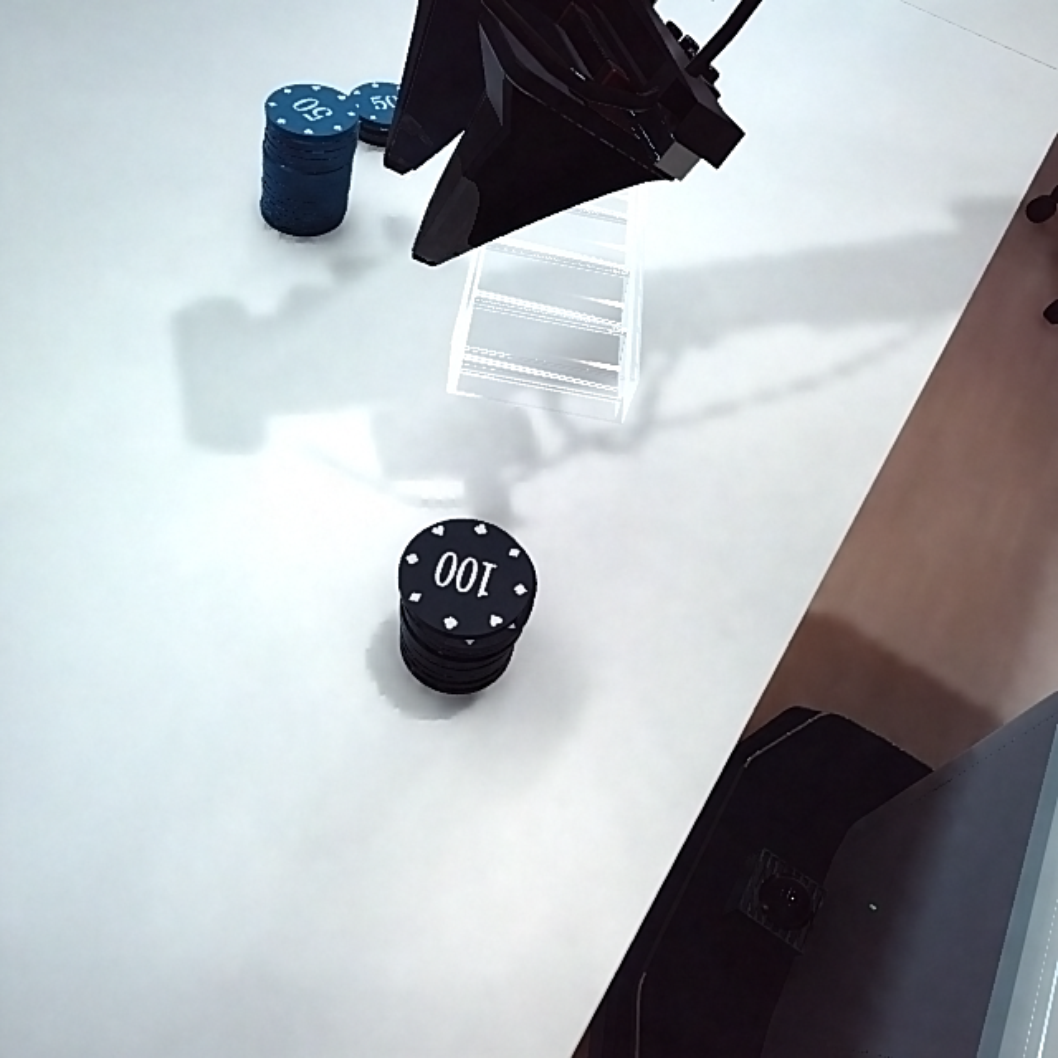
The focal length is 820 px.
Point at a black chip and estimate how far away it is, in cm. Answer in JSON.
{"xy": [478, 587], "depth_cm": 23.1}
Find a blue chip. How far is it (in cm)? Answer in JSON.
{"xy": [316, 114], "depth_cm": 34.2}
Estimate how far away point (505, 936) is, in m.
0.230
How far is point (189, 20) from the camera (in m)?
0.459
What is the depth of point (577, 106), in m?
0.194
